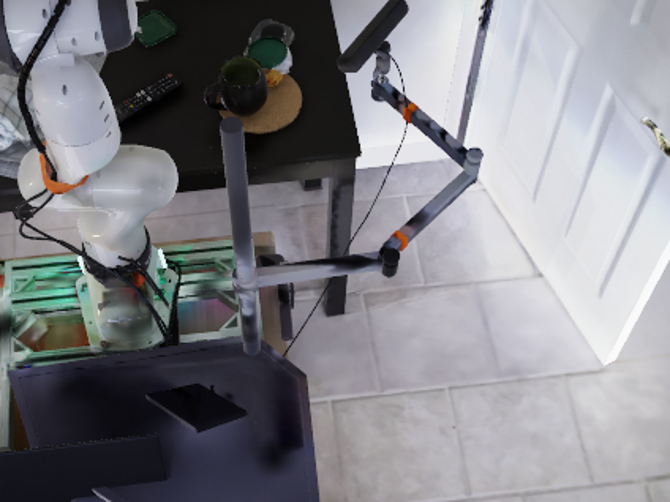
* **the black remote located at (x=163, y=90) camera range:** 2.35 meters.
* **further back: the black mug located at (x=239, y=93) or pixel (x=133, y=256):** The black mug located at (x=239, y=93).
* **depth reading for the flat green lid located at (x=154, y=32):** 2.46 meters.
* **pixel (x=149, y=436) depth:** 1.70 meters.
* **the black remote located at (x=163, y=90) / pixel (x=73, y=378) distance:** 0.75 meters.
* **closest between pixel (x=141, y=472) and pixel (x=165, y=101):** Pixel (x=141, y=472).
* **viewer distance to pixel (x=32, y=417):** 1.83 meters.
* **viewer distance to pixel (x=73, y=378):** 1.87 meters.
